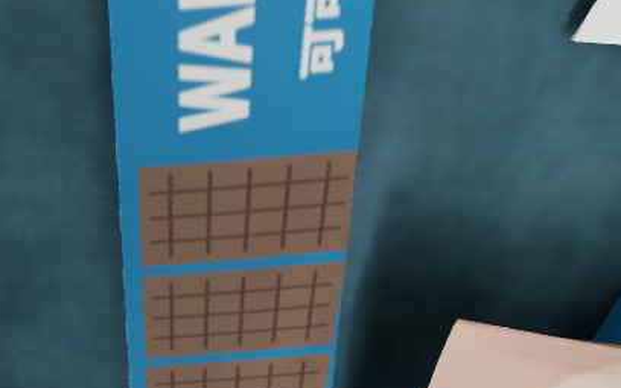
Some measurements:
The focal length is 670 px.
- what depth is the point at (x=127, y=32) at
(Unit: mm) Digits only.
= 115
- I'd like to know the distance between the point at (x=515, y=385) and the point at (x=198, y=260). (Unit: mm) Digits only.
= 83
- How long would a straight line from the point at (x=265, y=332) to the point at (x=250, y=151) be? (Unit: mm) Digits only.
= 49
- Find the depth of the point at (x=250, y=151). (Unit: mm) Digits only.
= 133
- What's the distance from my viewpoint to the point at (x=198, y=260)? (Unit: mm) Digits only.
= 146
- How far apart are the point at (x=127, y=32) and the point at (x=145, y=250) in real space, point to point? (Unit: mm) Digits only.
= 49
- Under 90 mm from the camera, the point at (x=172, y=102)? Reply YES or NO.
= NO.
- The point at (x=265, y=332): less than 90 mm from camera? Reply YES or NO.
= NO.
